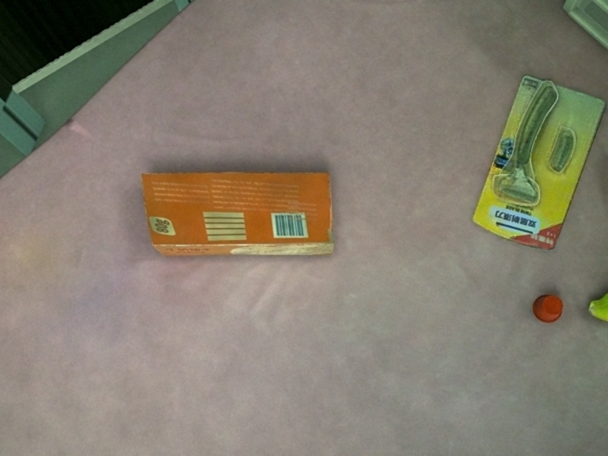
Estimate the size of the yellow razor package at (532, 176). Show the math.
Actual size ~ 19.3 cm
Edges: (509, 241), (565, 87)
Size in pixels = sqrt((565 - 509)**2 + (241 - 87)**2) = 164 px
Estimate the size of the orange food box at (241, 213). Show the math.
Actual size ~ 21.0 cm
Edges: (146, 214), (332, 213)
Size in pixels = sqrt((332 - 146)**2 + (214 - 213)**2) = 186 px
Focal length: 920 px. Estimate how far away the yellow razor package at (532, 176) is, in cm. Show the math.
Distance = focal length * actual size / size in pixels = 920 * 19.3 / 164 = 108.3 cm
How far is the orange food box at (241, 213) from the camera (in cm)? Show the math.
Distance = focal length * actual size / size in pixels = 920 * 21.0 / 186 = 103.9 cm
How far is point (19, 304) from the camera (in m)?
1.102
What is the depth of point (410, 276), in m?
1.038
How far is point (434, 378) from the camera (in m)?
1.010
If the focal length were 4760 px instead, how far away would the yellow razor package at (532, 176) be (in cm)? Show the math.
Distance = focal length * actual size / size in pixels = 4760 * 19.3 / 164 = 560.2 cm
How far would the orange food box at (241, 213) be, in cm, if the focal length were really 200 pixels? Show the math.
Distance = focal length * actual size / size in pixels = 200 * 21.0 / 186 = 22.6 cm
